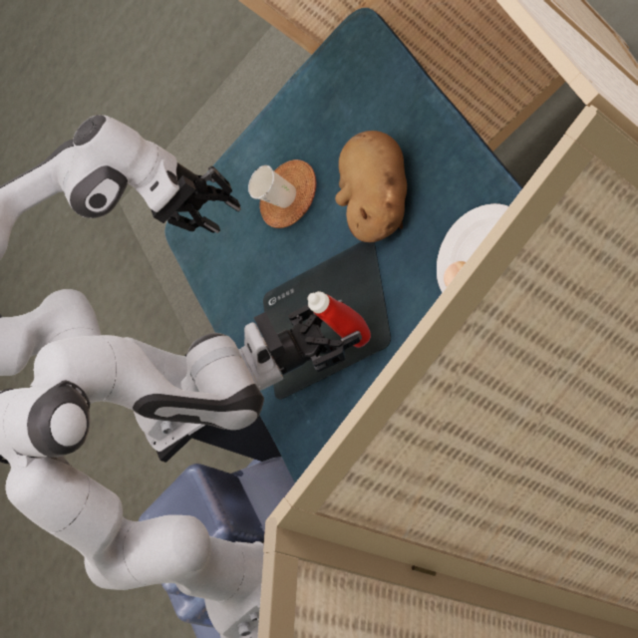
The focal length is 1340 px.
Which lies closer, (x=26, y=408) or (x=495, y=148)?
(x=26, y=408)

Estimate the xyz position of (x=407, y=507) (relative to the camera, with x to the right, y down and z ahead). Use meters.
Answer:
(0.092, 0.197, 1.394)

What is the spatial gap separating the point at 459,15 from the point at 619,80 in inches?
56.45

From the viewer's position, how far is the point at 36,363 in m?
2.17

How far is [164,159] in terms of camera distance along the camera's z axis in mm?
2408

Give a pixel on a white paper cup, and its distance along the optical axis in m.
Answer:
(277,191), 2.791 m

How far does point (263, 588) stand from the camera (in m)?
1.27

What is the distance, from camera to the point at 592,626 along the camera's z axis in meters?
1.73

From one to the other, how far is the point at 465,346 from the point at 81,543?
109.4cm

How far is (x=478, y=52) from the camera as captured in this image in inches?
125.61

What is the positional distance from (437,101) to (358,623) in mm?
1510

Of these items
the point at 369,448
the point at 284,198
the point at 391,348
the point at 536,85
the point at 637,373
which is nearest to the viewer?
the point at 369,448

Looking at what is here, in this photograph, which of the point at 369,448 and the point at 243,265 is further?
the point at 243,265

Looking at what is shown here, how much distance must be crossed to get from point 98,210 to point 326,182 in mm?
588

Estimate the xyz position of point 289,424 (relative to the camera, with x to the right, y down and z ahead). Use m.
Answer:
(-0.059, 0.209, 2.658)

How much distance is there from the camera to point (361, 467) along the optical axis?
131.5cm

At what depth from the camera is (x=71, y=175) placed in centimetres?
237.4

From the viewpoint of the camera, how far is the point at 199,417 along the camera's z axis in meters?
2.32

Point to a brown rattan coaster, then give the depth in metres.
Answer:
(301, 204), 2.816 metres

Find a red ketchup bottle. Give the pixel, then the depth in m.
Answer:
[347,324], 2.469 m

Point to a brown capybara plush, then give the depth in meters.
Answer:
[360, 164], 2.593 meters
